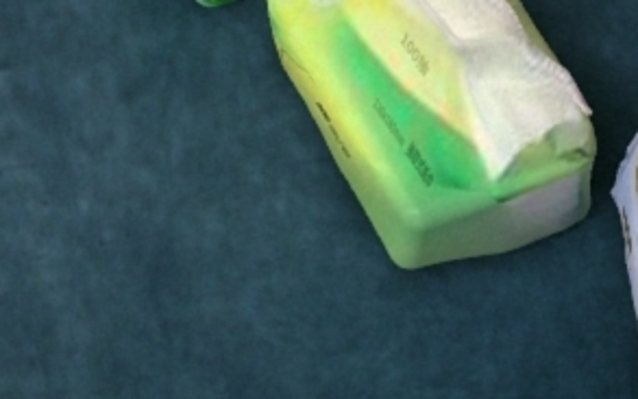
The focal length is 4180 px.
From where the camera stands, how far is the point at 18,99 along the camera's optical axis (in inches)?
73.76

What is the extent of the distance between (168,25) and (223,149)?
0.218 feet

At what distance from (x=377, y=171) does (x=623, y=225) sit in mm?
115

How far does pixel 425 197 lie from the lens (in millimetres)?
1797

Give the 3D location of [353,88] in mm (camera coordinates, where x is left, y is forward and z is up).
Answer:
(-15, 1817, 48)

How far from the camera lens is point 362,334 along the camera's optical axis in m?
1.83

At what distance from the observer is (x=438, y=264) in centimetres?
184.5

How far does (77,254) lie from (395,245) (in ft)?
0.46

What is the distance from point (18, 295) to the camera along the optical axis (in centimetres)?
183.6

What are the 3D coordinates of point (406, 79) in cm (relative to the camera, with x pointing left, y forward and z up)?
(-3.8, 181.8, 5.2)

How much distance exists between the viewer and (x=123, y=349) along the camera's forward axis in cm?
182.6

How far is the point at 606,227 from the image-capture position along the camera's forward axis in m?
1.85

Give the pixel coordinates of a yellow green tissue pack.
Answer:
(506,138)

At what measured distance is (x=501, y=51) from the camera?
181.4cm

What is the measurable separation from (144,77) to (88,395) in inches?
6.08
